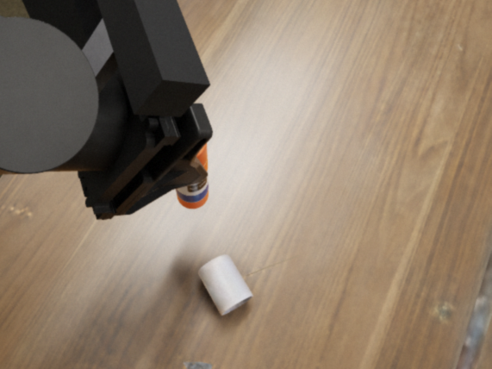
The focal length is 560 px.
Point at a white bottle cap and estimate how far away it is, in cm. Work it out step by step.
Pixel: (227, 274)
Endpoints: (208, 293), (240, 274)
Size in the image = √((240 − 208)² + (293 − 274)²) = 37 px
Physical size ≈ 3.3 cm
Depth = focal length × physical size / size in the image = 560 × 3.3 / 37 = 49.9 cm
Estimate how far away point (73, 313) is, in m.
0.51
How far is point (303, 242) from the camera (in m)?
0.55
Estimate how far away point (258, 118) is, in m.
0.60
